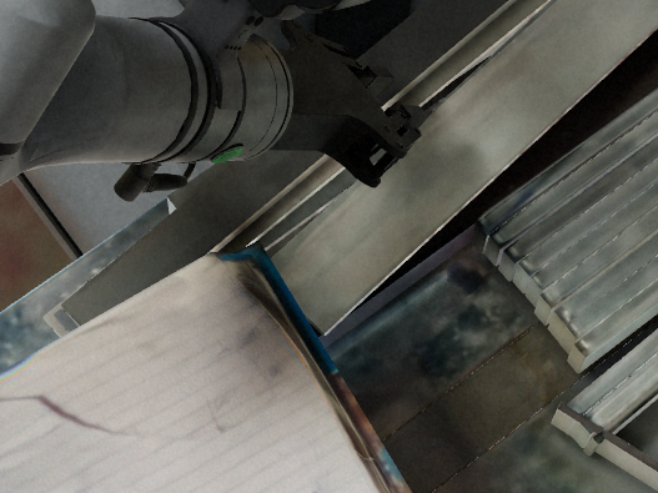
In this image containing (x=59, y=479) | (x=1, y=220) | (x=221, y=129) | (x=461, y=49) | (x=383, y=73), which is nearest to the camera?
(x=221, y=129)

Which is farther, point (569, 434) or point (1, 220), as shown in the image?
point (1, 220)

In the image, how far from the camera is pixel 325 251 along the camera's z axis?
3.359 ft

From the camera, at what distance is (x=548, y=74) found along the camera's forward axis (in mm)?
1061

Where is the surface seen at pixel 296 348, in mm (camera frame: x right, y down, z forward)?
(-14, 45, 894)

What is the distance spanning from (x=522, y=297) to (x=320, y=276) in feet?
0.391

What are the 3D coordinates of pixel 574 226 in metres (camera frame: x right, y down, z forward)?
(0.129, -0.010, 1.053)

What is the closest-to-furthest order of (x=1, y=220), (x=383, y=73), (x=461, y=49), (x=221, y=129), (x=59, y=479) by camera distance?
(x=221, y=129)
(x=59, y=479)
(x=383, y=73)
(x=461, y=49)
(x=1, y=220)

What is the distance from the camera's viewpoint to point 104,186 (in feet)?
5.307

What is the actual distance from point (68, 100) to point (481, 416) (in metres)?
0.376

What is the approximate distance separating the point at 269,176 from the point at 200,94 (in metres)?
0.239

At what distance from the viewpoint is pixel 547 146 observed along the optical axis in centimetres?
107.0

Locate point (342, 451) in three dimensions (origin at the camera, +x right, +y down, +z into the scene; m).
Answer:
(0.006, 0.090, 0.883)

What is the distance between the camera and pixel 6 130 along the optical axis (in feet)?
2.286

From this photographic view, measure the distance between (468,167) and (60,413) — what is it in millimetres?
269

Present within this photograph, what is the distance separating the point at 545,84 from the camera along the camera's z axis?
3.473 feet

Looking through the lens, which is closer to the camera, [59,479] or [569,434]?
[59,479]

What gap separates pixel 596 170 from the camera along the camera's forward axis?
106.4 cm

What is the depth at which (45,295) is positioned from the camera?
1.066 m

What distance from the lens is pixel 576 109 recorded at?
1.078m

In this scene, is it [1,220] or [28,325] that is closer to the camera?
[28,325]

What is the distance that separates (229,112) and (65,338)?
14.9 centimetres

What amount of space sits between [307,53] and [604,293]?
21.6 cm
